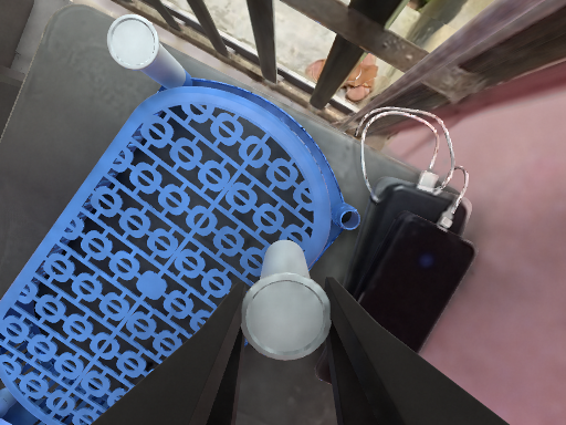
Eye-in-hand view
The white plastic cylinder located at (283,321) appears at a camera distance of 10.1 centimetres.
The distance from the camera to the blue plastic tray located at (299,143) is 21.8 centimetres.
From the viewpoint of this photo, the black power bank located at (405,193) is 26.4 centimetres away.
The camera's distance to the spot at pixel (217,275) comes out to 22.9 centimetres.
The z-distance from the camera to the spot at pixel (43,258) is 22.6 centimetres.
Seen from the camera, the spot at pixel (212,12) lies at a depth of 97.1 centimetres.
